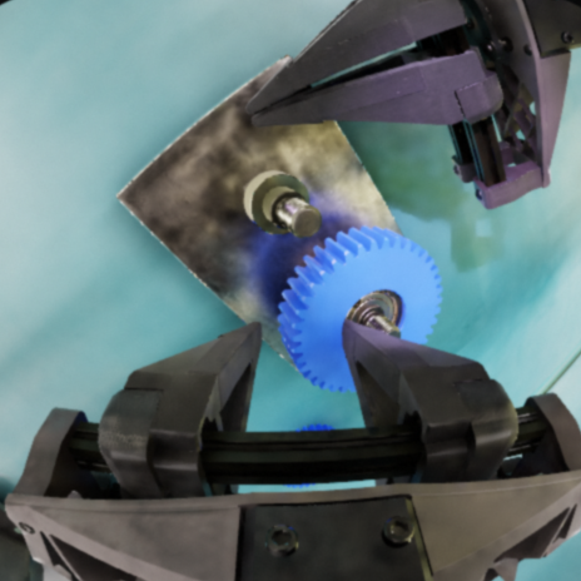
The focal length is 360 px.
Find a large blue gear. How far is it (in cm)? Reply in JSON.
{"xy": [324, 297], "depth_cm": 15.1}
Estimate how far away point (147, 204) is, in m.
0.148
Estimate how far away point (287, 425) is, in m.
0.275
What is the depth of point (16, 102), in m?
0.124
